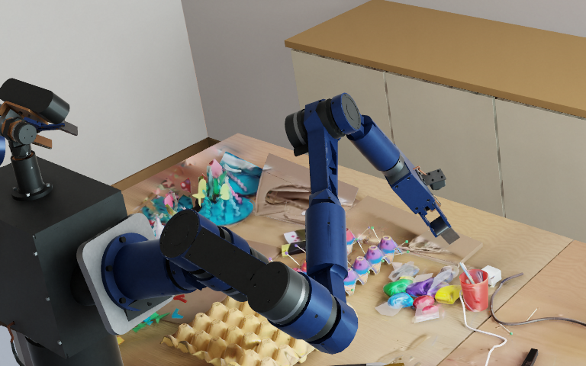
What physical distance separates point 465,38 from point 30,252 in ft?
6.483

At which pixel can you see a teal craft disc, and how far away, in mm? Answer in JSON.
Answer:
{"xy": [238, 210], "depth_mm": 3315}

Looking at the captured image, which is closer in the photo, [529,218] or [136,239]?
[136,239]

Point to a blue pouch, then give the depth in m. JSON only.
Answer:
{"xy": [399, 302], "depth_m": 2.815}

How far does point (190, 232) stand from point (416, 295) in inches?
37.75

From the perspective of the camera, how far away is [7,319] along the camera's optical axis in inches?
93.84

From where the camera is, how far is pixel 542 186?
3.508 meters

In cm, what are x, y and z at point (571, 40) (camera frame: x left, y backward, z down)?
(-77.4, -371.5, -39.8)

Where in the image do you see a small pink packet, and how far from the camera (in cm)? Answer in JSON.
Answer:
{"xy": [427, 314], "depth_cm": 277.2}

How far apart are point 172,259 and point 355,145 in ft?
1.099

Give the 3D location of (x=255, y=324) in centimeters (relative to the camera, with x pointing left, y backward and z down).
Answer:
(7.8, -280.1, 29.7)

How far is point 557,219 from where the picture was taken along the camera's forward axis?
3517 millimetres

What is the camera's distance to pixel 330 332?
181.7 centimetres

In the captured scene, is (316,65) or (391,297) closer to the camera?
(391,297)

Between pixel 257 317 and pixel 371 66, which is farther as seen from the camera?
pixel 371 66

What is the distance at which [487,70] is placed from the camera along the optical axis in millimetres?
3608

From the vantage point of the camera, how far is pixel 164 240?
202.9 cm

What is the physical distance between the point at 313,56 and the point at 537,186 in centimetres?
84.7

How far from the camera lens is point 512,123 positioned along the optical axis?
3.496m

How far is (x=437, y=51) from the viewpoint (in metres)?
3.791
